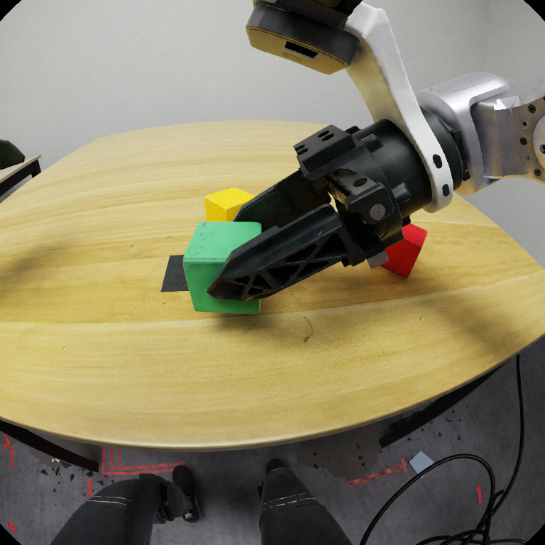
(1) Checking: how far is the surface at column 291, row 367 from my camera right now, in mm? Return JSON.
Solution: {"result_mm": 154}
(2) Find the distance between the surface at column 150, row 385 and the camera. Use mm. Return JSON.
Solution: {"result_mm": 136}
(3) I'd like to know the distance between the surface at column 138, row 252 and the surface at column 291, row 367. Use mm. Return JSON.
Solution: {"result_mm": 189}
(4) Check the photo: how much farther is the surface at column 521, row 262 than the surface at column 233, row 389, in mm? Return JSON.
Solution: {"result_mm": 135}
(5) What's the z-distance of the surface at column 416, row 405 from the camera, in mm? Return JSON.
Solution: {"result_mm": 138}
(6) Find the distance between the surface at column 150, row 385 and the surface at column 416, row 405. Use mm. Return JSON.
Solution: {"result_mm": 175}
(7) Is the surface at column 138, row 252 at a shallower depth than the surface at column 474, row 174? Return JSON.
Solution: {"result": false}
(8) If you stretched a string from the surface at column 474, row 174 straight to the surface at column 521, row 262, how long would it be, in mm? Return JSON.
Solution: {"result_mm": 366}
